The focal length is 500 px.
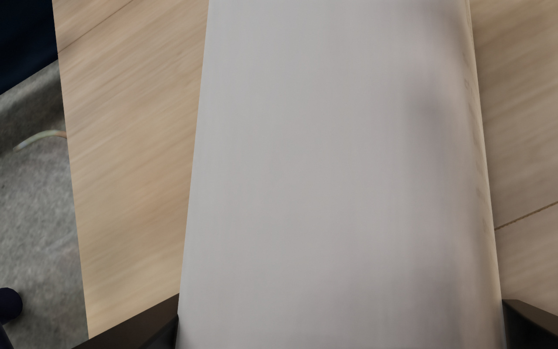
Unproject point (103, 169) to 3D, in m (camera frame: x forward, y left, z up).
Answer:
(0.195, 0.068, 0.002)

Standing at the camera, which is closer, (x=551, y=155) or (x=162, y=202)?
(x=551, y=155)

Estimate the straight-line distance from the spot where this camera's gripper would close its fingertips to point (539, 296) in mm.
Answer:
50

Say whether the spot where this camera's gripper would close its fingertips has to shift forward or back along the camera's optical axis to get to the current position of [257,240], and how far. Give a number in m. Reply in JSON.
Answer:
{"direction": "back", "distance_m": 0.024}

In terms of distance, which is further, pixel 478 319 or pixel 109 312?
pixel 109 312

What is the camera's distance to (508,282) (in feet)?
0.397

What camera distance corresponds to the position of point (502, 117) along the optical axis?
0.439ft

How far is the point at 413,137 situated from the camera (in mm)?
79

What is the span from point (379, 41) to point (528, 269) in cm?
7.1

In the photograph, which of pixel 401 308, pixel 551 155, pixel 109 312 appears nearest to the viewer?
pixel 401 308

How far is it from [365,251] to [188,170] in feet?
0.365

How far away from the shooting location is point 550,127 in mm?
128

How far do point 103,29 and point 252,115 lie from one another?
159 millimetres

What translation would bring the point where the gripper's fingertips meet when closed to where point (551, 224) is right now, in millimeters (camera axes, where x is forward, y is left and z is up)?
(14, -54, 19)

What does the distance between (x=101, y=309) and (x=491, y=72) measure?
0.147 m

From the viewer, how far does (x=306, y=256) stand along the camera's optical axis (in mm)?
78

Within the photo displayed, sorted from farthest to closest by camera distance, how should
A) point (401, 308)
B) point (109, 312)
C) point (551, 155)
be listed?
point (109, 312) > point (551, 155) > point (401, 308)

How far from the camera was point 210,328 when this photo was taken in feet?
0.270

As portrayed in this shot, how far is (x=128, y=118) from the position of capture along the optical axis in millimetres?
197

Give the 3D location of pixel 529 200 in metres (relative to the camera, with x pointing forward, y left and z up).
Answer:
(0.124, -0.062, -0.007)

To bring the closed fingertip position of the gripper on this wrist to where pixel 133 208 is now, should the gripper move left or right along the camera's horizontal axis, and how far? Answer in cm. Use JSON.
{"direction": "left", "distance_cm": 6.5}

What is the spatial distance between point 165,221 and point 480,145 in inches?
4.45

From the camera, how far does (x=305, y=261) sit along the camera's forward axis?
0.256 ft

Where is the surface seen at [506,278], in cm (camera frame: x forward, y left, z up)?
(12.1, -5.5, -2.5)

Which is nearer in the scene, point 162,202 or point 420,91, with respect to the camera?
point 420,91

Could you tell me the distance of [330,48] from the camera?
8.9 centimetres

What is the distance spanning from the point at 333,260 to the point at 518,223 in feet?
0.230
